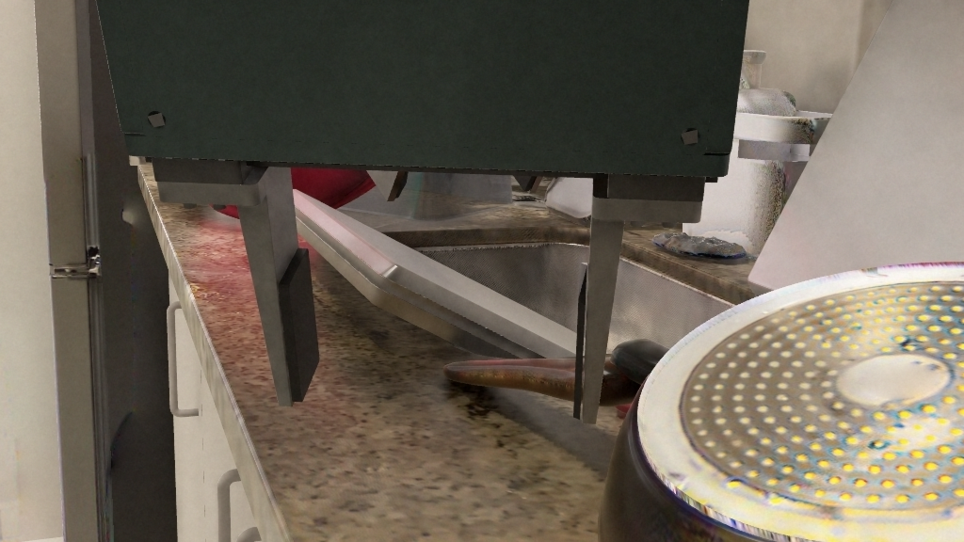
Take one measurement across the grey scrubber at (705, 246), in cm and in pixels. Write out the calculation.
True size ≈ 9.4 cm
Opposite edges: (652, 240), (746, 252)
Size in pixels = √((746 − 652)² + (252 − 240)²) = 95 px
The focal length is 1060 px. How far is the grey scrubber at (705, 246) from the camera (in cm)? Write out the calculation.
Depth = focal length × true size / size in pixels = 1060 × 9.4 / 95 = 104.9 cm
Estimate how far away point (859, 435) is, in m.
0.35
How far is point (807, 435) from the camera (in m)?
0.36
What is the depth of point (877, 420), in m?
0.36
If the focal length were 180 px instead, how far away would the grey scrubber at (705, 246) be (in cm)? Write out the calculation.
Depth = focal length × true size / size in pixels = 180 × 9.4 / 95 = 17.8 cm
